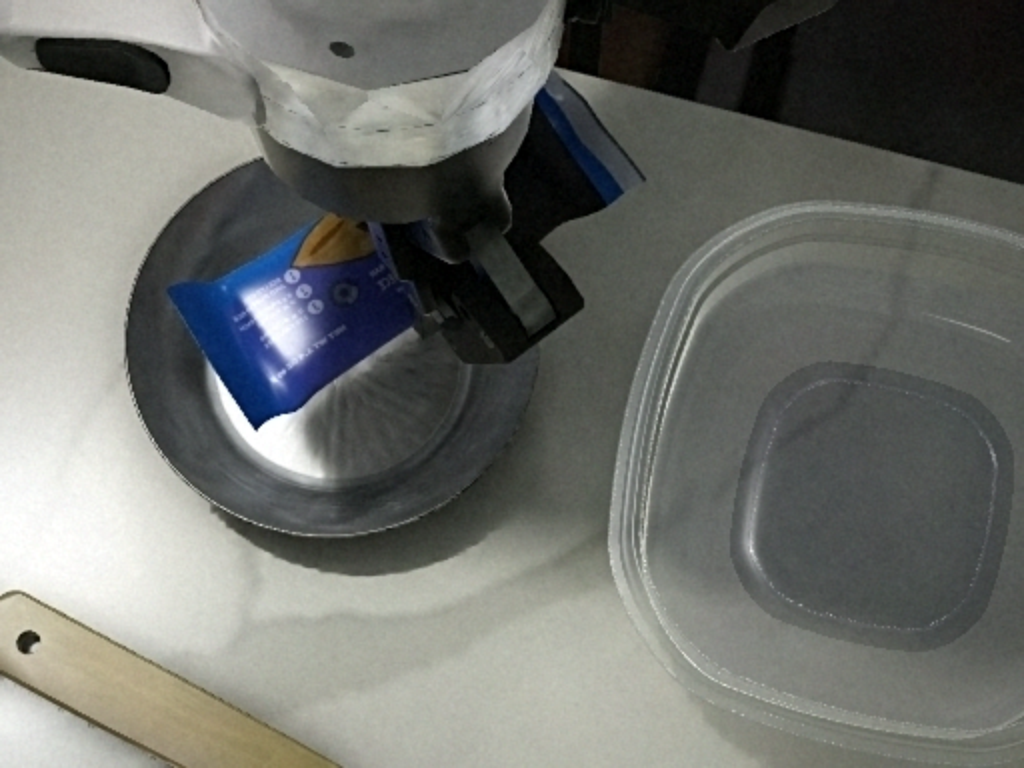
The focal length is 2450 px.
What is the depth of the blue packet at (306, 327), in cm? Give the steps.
Actual size ≈ 4.4 cm
Endpoints: (265, 254), (335, 378)
Apparent size = √((335 - 265)² + (378 - 254)²) = 142 px
Distance = focal length · actual size / apparent size = 2450 · 4.4 / 142 = 75.9 cm
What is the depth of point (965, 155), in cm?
181.6
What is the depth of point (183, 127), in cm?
83.7
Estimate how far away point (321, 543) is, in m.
0.797
